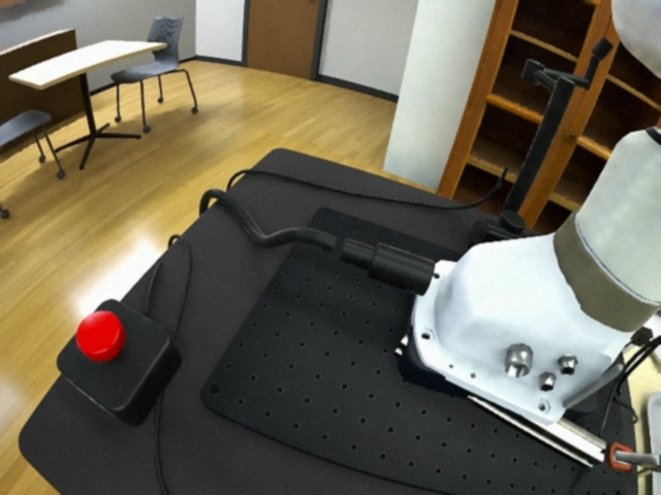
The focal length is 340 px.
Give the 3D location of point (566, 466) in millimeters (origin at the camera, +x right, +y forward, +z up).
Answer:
(233, 230, -217)

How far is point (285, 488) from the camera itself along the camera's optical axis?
0.223 meters

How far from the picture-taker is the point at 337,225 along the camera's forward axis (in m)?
0.443

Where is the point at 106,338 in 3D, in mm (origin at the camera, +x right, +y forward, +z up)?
(-170, 215, -70)

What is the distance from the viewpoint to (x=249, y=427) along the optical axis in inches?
9.69

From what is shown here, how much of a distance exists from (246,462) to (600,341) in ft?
0.979

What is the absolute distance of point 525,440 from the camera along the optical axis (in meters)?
0.254

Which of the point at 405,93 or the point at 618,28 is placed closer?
the point at 618,28

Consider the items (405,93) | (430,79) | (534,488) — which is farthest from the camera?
(405,93)

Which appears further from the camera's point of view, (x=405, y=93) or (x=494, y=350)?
(x=405, y=93)

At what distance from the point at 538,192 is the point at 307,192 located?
1276mm

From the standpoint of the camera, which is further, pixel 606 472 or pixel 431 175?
pixel 431 175

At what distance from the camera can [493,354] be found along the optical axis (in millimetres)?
256

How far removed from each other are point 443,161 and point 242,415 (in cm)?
196.7

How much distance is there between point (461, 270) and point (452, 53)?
1.709m

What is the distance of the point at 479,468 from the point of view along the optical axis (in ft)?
0.769

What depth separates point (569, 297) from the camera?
0.211 meters

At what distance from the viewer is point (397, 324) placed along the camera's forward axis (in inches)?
13.46

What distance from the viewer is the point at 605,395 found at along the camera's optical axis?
0.949 feet

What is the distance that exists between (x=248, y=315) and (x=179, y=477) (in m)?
0.170

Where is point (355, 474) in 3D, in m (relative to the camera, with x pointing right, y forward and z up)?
(0.021, 0.238, -0.188)

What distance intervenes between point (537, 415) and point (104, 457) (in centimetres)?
37.7

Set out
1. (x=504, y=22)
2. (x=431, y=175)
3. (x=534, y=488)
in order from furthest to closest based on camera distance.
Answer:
(x=431, y=175)
(x=504, y=22)
(x=534, y=488)
